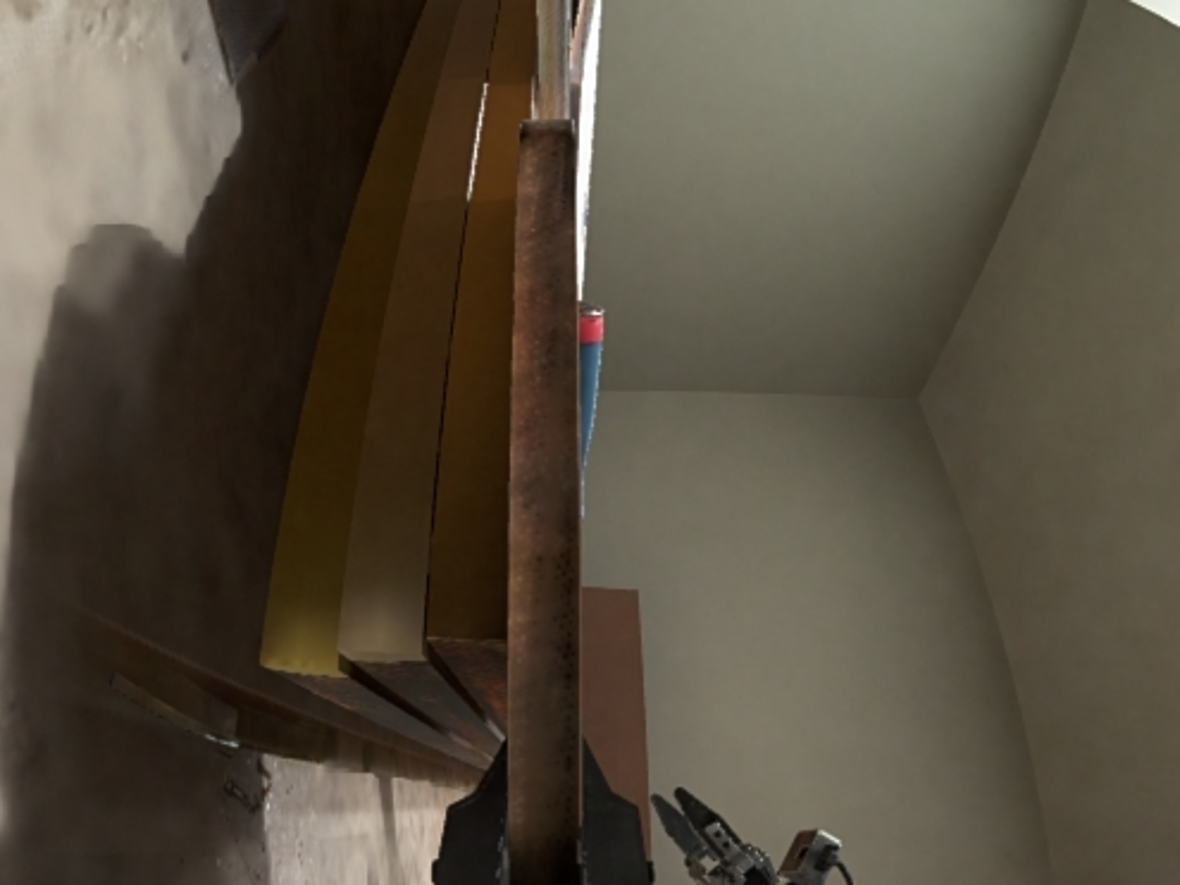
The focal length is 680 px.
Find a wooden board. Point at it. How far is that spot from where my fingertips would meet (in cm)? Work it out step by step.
Where the fingertips would meet: pixel (545, 736), depth: about 15.8 cm
Wooden board: pixel (535, 828), depth: about 11.7 cm
Ahead = object depth - fingertip depth = 11.7 - 15.8 = -4.1 cm
Right of the fingertips: about -0.1 cm
Down from the fingertips: about 0.3 cm
Straight-line distance = sqrt(ahead^2 + right^2 + down^2) = sqrt((-4.1)^2 + (-0.1)^2 + 0.3^2) = 4.1 cm
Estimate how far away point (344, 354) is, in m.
0.190
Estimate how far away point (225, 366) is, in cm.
26.8
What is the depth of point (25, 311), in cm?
14.0
